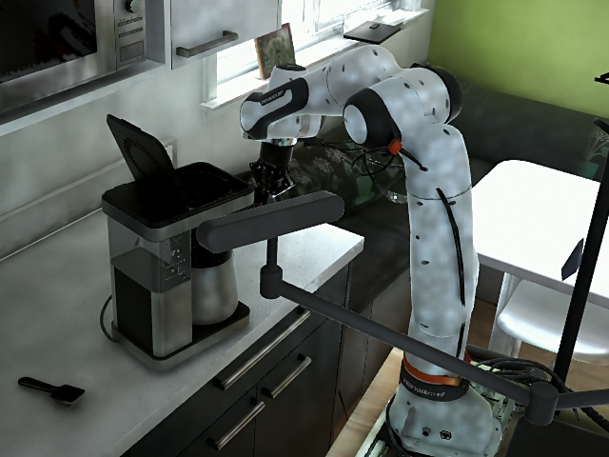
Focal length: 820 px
Prompt: Can you tell how far the dark flat slab near (377, 35) is from the camera?
Response: 3.15 metres

Prompt: Could you check if the small black scoop near (61, 397) is closer to the camera than 2 metres? Yes or no?
Response: Yes

Prompt: Please tell me the depth of the spot at pixel (53, 5) as seen from the camera.
Response: 1.40 metres

Prompt: What's the 3D distance the spot at pixel (589, 218) to the spot at pixel (1, 49)?
Response: 1.99 metres

Prompt: what depth is the spot at pixel (92, 191) at
Response: 2.15 metres

Prompt: Need depth of the spot at pixel (589, 218) from the camera.
Response: 2.70 metres

Prompt: What's the z-distance of the spot at pixel (485, 248) from the camera?
Response: 2.49 metres

